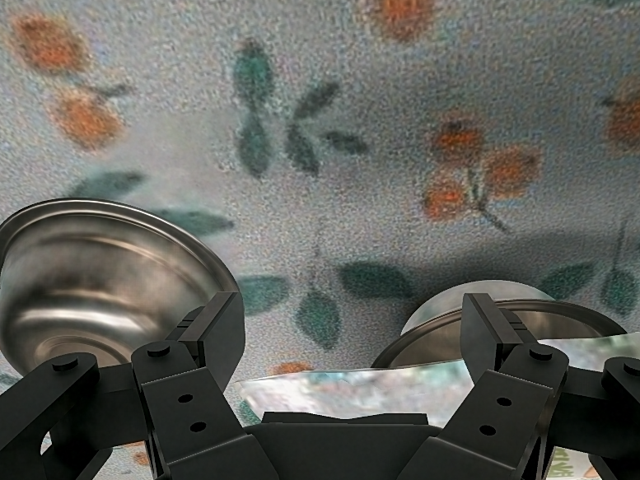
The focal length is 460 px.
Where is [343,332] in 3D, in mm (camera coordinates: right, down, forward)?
(14, 54, 266)

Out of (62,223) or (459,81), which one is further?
(62,223)

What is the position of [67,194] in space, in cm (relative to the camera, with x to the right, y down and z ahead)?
(-11.4, -2.0, 22.0)

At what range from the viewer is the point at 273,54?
17.6 cm

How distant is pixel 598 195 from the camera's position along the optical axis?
20.1cm

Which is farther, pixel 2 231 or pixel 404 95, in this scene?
pixel 2 231

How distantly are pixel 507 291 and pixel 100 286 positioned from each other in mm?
182

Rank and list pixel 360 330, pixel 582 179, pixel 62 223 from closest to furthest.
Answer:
pixel 582 179 < pixel 62 223 < pixel 360 330

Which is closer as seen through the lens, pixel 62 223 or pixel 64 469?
pixel 64 469

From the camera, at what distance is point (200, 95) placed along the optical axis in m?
0.187

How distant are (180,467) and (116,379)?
0.053m

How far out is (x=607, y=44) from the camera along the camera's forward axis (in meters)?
0.164

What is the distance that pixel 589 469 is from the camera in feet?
0.569

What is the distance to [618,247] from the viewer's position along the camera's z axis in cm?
21.7

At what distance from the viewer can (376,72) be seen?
0.177 meters

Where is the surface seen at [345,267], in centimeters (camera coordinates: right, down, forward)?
(1.4, 1.5, 23.6)

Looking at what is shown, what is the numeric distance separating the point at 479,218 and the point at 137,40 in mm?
159

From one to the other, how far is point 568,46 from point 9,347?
0.267m

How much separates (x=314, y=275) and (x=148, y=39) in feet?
0.417

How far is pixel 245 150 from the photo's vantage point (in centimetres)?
20.0

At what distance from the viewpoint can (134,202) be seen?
220 mm

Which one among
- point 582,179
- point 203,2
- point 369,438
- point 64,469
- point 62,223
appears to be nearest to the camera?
point 369,438

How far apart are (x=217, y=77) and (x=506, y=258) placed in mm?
157
